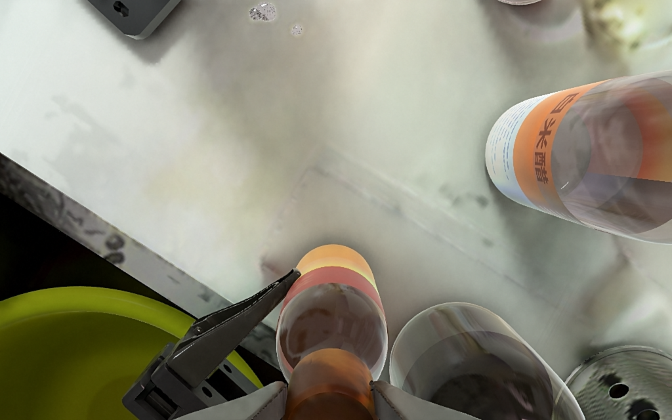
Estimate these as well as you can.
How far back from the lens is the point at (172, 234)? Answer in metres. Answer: 0.320
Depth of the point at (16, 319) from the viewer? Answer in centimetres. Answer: 40.1
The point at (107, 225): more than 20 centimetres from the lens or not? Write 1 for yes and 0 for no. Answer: 1
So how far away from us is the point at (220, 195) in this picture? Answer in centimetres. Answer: 31.7
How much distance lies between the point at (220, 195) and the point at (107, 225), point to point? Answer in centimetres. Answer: 7.7
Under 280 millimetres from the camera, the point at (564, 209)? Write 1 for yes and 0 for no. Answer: 1
